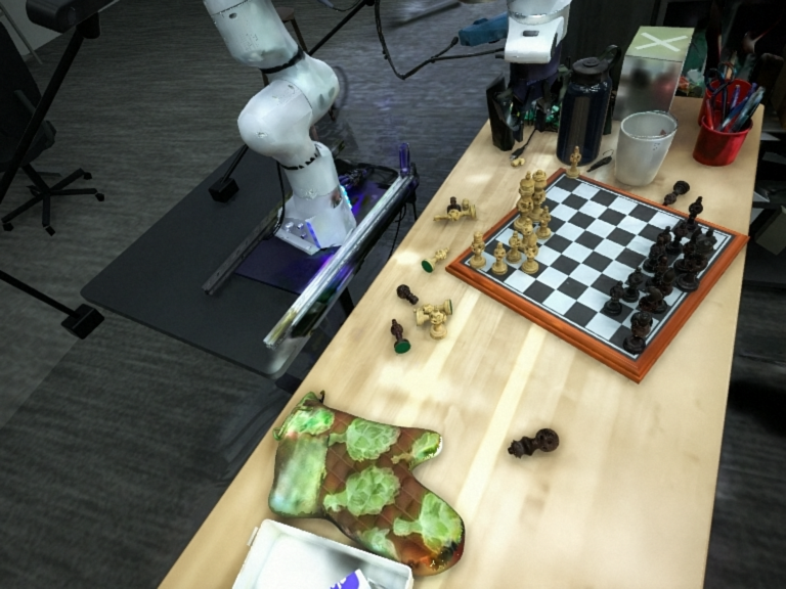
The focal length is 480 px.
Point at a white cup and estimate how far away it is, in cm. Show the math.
Pixel: (647, 145)
Edge pixels: (618, 137), (665, 156)
Size in pixels = √((665 - 618)² + (156 - 137)²) = 51 px
Actual size ≈ 9.4 cm
Distance = focal length × actual size / size in pixels = 480 × 9.4 / 51 = 88.5 cm
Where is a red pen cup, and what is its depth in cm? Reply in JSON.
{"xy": [726, 145], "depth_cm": 94.7}
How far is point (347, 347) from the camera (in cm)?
83.3
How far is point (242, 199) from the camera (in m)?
1.412
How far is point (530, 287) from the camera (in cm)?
83.1
